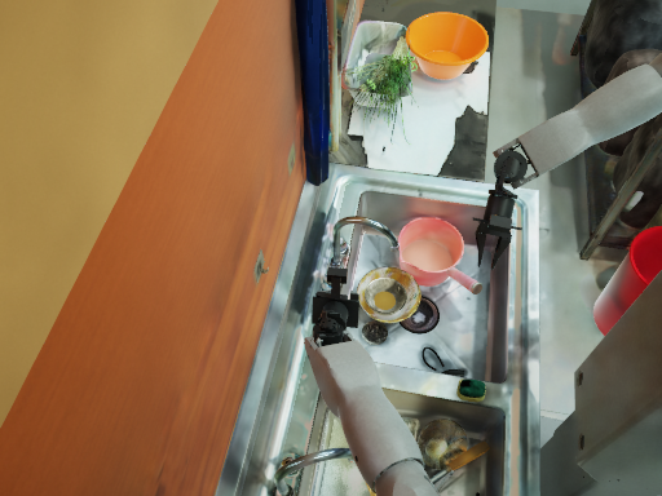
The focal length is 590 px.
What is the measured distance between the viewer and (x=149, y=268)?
0.652 metres

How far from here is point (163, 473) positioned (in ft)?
2.610

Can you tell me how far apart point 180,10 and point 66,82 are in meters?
0.223

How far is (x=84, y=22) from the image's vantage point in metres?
0.464

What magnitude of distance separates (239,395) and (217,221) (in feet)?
1.452

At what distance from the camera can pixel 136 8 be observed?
1.770 feet

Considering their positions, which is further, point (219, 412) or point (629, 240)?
point (629, 240)

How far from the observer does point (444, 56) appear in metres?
1.918

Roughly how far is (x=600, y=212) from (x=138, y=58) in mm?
2190

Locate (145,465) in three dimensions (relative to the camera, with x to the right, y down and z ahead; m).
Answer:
(-0.230, 0.271, 0.728)

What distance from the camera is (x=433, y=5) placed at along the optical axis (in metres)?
2.079

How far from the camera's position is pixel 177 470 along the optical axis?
2.797ft

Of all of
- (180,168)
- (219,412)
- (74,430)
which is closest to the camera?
(74,430)

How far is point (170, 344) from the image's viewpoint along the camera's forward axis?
748 millimetres

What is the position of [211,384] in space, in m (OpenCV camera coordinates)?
(-0.194, 0.222, 0.953)

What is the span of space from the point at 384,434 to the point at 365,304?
0.693m

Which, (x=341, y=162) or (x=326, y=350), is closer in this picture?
(x=326, y=350)
